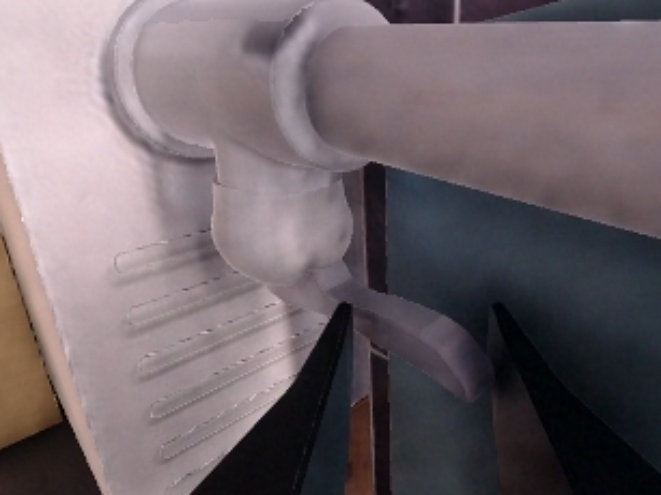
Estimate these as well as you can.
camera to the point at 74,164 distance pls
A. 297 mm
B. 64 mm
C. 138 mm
C. 138 mm
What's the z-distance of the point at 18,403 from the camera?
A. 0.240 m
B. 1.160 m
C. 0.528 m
A. 0.240 m
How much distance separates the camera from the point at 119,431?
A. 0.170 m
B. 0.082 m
A. 0.170 m
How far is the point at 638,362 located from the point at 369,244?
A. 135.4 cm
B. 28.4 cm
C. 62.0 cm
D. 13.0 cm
D. 13.0 cm
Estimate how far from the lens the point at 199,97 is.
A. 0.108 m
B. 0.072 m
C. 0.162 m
A. 0.108 m
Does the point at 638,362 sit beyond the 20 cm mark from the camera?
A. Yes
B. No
B. No
